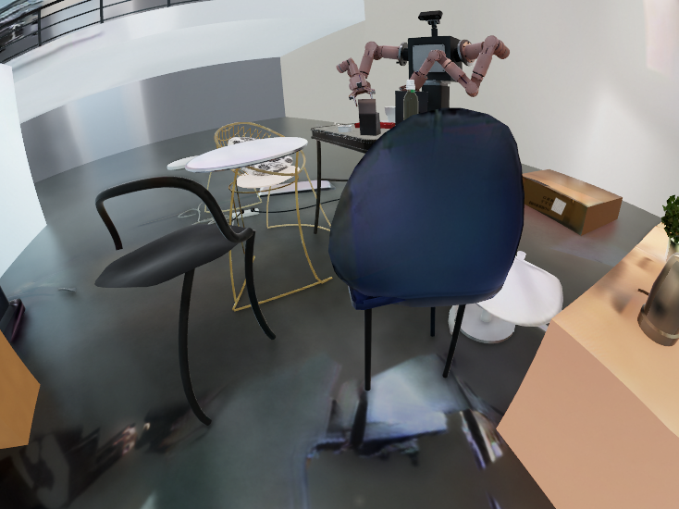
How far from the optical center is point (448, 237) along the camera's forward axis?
588mm

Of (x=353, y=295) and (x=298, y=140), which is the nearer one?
(x=353, y=295)

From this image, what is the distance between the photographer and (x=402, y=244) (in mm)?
589

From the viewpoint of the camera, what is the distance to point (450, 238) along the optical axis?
0.589 metres

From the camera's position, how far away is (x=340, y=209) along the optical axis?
1.709 feet

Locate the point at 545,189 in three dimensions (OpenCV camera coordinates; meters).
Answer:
(1.592, -0.507, 2.072)

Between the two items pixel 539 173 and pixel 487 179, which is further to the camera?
pixel 539 173

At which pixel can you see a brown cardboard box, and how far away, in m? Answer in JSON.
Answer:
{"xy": [574, 199], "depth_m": 1.839}

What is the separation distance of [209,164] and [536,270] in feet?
4.096

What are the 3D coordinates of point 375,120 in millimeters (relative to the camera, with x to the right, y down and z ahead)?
(151, -567, 1262)

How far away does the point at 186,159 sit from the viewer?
245.9 centimetres

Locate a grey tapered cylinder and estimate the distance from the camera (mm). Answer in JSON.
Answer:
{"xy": [663, 329], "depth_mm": 408}

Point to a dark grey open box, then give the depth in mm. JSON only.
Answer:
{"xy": [368, 111], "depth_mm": 1252}

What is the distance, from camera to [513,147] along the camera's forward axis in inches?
20.48

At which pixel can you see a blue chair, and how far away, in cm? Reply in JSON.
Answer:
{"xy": [453, 188], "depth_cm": 54.4}

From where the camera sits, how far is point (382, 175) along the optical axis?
1.618ft

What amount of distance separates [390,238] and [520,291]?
2.083 ft

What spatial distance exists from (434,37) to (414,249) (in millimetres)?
1606

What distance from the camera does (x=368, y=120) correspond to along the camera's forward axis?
127.4 centimetres

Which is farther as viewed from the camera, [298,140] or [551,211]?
[551,211]

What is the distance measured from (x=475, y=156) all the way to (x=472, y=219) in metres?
0.131

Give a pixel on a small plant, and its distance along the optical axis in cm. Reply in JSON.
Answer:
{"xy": [676, 223], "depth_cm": 58.7}

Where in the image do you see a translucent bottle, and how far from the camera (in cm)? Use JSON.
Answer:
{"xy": [409, 102], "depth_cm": 119.6}
